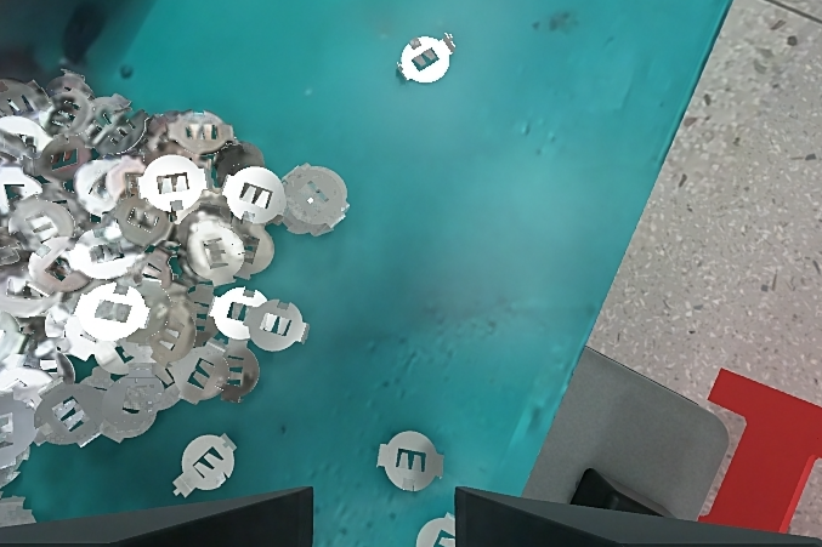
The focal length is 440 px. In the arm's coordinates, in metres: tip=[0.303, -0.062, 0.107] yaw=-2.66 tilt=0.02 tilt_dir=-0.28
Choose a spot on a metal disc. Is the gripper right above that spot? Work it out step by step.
Metal disc: pixel (409, 439)
Spot straight below the gripper: (388, 444)
Offset right in the picture ≈ 0.007 m
Offset up in the picture ≈ 0.001 m
Picture right, in the arm's axes = (cos(yaw), sin(yaw)) = (cos(-2.66), sin(-2.66)) = (-0.886, -0.463)
Picture up, in the arm's axes = (-sin(yaw), cos(yaw)) = (0.463, -0.886)
Move = offset right × picture right + offset up × picture up = 0.007 × (-0.886, -0.463) + 0.001 × (0.463, -0.886) = (-0.006, -0.004) m
Goal = tip + move = (0.303, -0.062) + (-0.006, -0.004) = (0.297, -0.066) m
Distance to move = √((-0.006)² + (-0.004)²) = 0.007 m
Lined up (within 0.02 m)? 0.007 < 0.02, so yes
